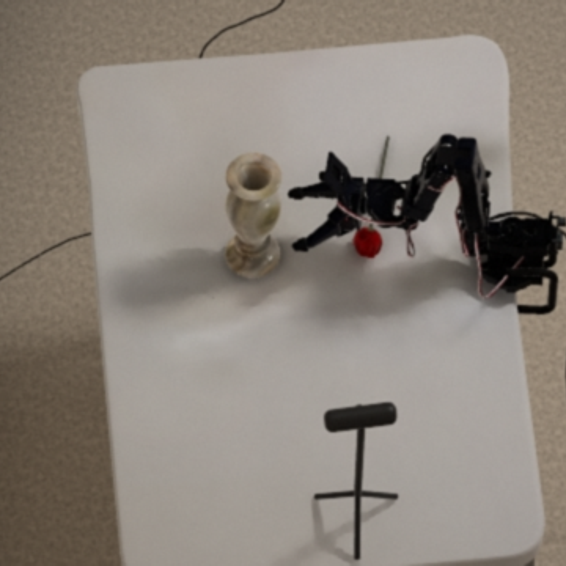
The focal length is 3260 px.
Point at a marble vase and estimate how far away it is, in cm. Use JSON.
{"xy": [260, 209], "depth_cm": 428.0}
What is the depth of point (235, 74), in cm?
458.6
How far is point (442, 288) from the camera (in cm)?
440.2
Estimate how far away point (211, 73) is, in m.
4.587
